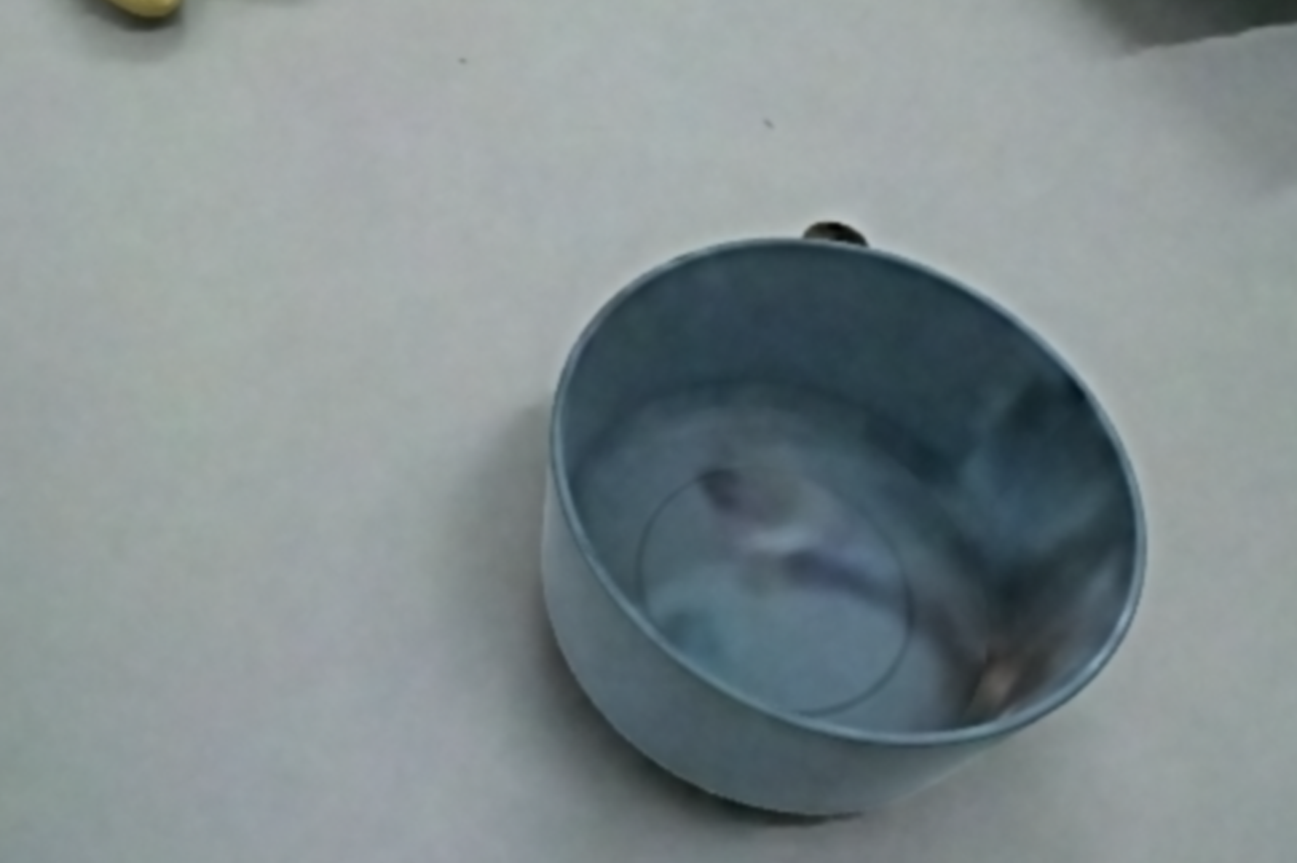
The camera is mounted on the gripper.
the blue grey bowl aperture needed (centimetres) ... 12
the blue grey bowl distance to camera (centimetres) ... 27
